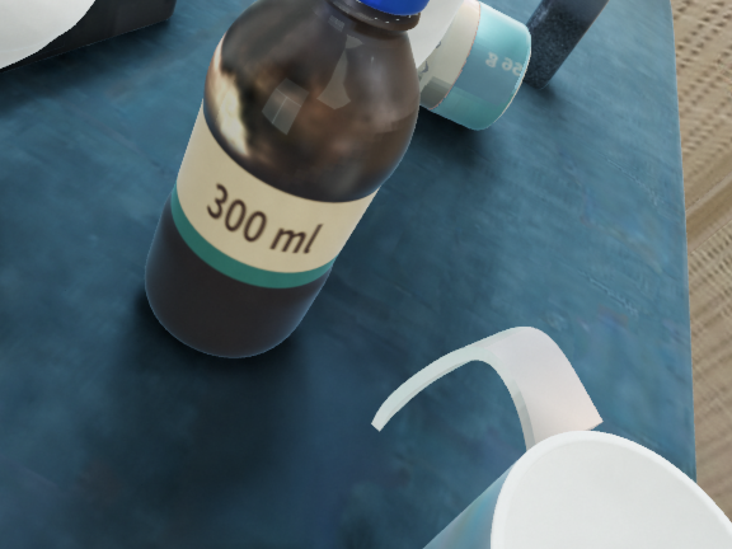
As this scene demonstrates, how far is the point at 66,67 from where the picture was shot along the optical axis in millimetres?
315

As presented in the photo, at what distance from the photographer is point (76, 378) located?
0.23 meters

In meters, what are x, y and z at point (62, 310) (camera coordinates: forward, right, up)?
(0.242, -0.102, -0.012)

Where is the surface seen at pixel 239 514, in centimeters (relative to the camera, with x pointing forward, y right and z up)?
(22.4, -4.0, -7.6)

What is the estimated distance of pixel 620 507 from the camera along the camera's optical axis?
0.596ft

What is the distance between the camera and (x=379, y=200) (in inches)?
13.79

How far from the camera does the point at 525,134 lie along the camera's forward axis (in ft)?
1.50

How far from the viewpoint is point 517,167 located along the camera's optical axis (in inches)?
16.78

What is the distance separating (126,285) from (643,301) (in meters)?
0.28

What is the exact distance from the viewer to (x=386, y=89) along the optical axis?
180mm

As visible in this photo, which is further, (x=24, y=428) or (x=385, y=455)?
(x=385, y=455)

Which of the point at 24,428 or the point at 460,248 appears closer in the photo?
the point at 24,428

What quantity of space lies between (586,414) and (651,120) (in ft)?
1.50

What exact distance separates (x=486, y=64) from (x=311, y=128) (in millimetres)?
228

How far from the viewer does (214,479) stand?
227 mm

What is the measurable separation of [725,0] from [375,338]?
0.87m
